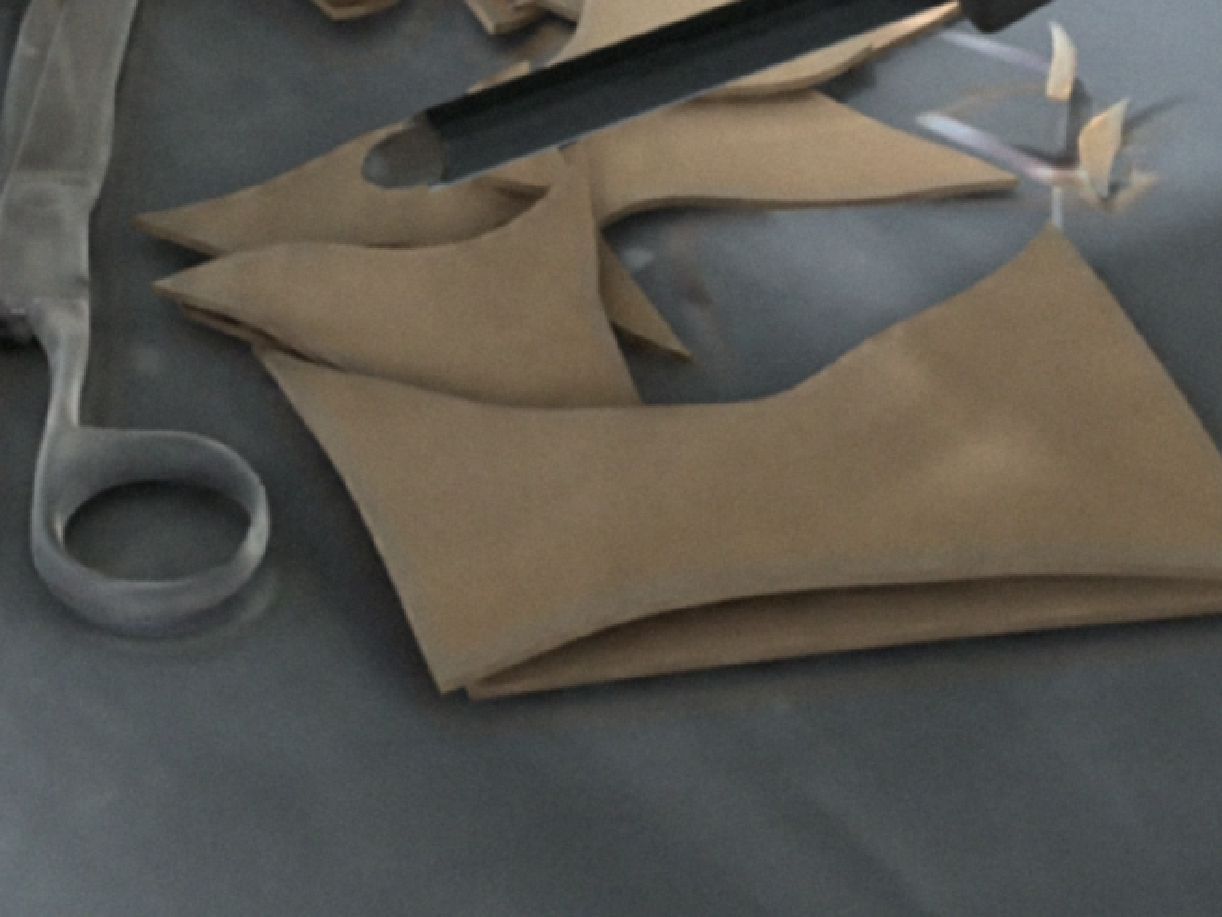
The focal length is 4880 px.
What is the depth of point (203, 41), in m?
0.692
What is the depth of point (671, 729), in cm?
55.0
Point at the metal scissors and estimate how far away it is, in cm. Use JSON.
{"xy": [36, 204], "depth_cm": 63.9}
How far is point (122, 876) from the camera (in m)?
0.525
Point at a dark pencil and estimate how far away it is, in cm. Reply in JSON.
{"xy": [708, 66], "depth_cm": 51.3}
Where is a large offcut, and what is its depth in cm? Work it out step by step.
Position in the image: (1096, 431)
Opposite edges: (359, 507), (1183, 397)
Size in pixels = √((1183 − 359)² + (507 − 397)²) = 831 px
Actual size ≈ 10.3 cm
Depth = focal length × actual size / size in pixels = 4880 × 10.3 / 831 = 60.5 cm
